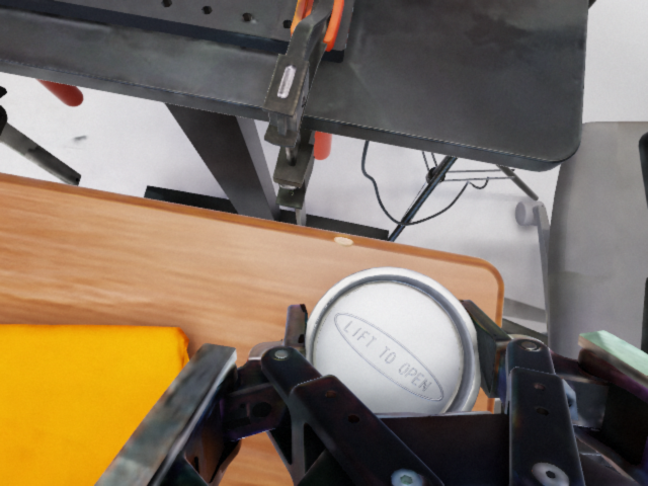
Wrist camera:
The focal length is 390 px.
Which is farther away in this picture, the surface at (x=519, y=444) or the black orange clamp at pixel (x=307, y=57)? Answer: the black orange clamp at pixel (x=307, y=57)
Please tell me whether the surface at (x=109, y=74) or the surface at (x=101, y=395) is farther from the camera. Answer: the surface at (x=109, y=74)
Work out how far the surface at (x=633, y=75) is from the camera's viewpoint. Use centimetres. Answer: 110.2 centimetres
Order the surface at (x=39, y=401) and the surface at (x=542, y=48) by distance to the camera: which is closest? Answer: the surface at (x=39, y=401)
